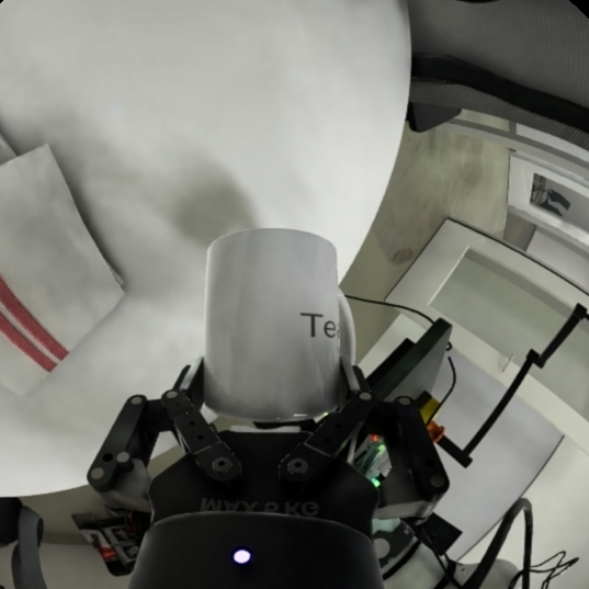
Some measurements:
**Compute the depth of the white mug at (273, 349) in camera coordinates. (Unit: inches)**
5.2 inches

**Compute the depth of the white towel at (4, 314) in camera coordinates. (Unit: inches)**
4.5 inches

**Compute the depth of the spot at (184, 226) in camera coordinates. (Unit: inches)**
8.5 inches

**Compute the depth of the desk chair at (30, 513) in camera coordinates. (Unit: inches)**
15.7 inches

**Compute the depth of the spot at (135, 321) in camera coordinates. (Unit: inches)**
8.9 inches

